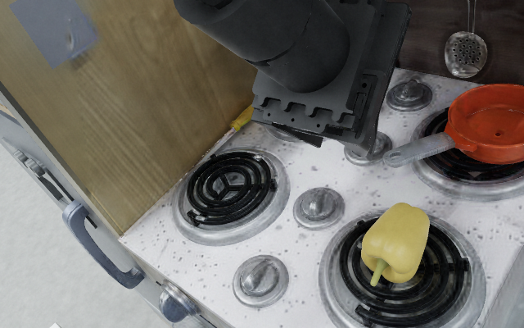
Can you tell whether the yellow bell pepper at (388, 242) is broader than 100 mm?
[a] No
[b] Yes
[a] No
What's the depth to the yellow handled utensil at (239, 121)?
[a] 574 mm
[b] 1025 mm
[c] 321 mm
[a] 574 mm
